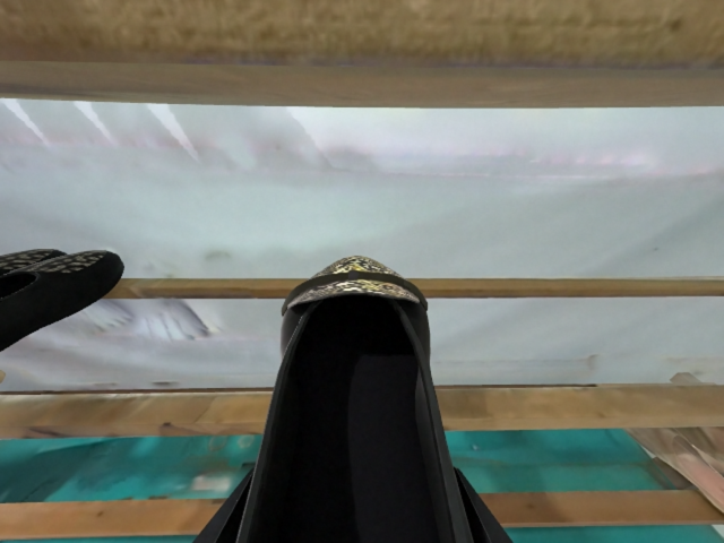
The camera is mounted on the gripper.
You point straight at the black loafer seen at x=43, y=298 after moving 0.354 m to the left and 0.002 m up.
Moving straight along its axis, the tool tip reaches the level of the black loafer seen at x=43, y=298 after 0.184 m.
